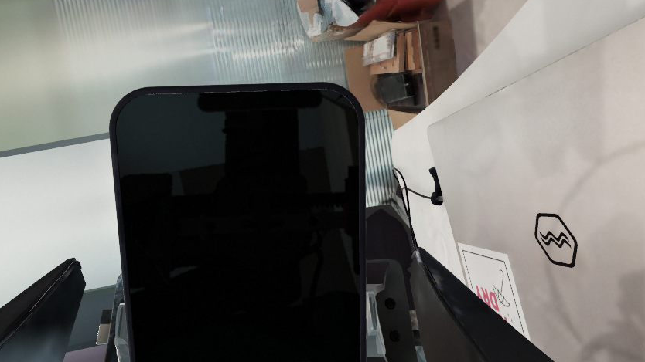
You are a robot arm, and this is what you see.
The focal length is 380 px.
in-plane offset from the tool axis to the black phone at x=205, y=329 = left 1.7 cm, down 3.4 cm
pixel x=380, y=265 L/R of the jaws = right
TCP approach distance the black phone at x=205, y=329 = 0.7 cm
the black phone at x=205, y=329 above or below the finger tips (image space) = below
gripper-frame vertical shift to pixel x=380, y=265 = down 7.3 cm
